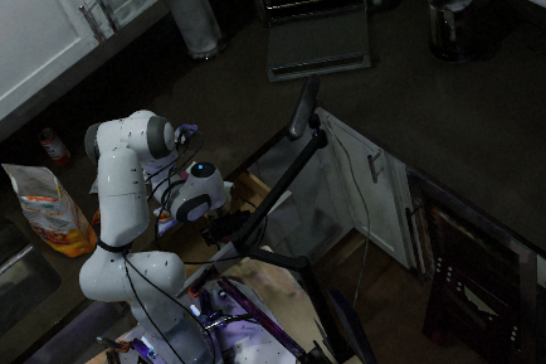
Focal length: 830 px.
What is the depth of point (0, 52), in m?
2.174
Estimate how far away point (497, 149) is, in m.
2.357
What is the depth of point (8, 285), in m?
2.776
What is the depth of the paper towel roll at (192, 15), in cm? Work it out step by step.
True size ≈ 12.5 cm
Edges: (176, 22), (211, 8)
Size in pixels = √((211 − 176)² + (22 − 8)²) = 38 px
Distance from the camera = focal length × true size / size in pixels = 830 × 12.5 / 38 = 273.0 cm
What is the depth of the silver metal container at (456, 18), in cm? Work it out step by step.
True size ≈ 14.7 cm
Edges: (428, 18), (478, 18)
Size in pixels = 478 − 428 = 50 px
Distance from the camera = focal length × true size / size in pixels = 830 × 14.7 / 50 = 244.0 cm
